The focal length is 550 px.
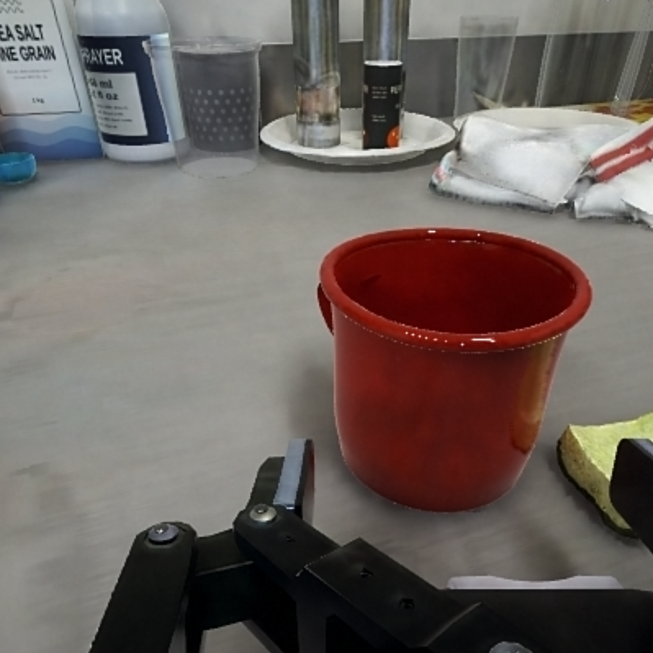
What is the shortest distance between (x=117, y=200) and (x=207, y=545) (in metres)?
0.481

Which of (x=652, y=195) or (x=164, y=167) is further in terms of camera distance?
(x=164, y=167)

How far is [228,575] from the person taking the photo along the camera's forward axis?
0.329 ft

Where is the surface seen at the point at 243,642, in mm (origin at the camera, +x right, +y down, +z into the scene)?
(-26, 97, 157)

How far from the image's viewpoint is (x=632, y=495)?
0.138 metres

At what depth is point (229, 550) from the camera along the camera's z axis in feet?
0.345

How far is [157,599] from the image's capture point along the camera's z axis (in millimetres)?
85

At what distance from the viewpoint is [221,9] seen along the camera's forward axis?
714 millimetres

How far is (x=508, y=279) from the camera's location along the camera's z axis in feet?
0.721

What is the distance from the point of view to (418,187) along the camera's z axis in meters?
0.554

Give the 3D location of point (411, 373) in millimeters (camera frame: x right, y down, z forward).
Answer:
(26, 15, 167)

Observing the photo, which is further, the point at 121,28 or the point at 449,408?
the point at 121,28

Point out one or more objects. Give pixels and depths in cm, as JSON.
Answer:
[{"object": "clear drinking glass", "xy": [480, 85], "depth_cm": 74.9}, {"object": "spray bottle", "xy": [115, 12], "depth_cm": 57.1}, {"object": "white towel", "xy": [493, 161], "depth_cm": 49.9}, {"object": "clear plastic container", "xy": [208, 136], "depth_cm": 56.2}, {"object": "red mug", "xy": [406, 306], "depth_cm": 23.9}]

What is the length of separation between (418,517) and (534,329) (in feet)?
0.285

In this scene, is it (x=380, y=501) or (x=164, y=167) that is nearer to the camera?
(x=380, y=501)

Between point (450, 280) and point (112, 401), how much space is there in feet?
0.553

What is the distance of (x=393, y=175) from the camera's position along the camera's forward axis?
23.16 inches

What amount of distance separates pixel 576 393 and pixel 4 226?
1.495 feet
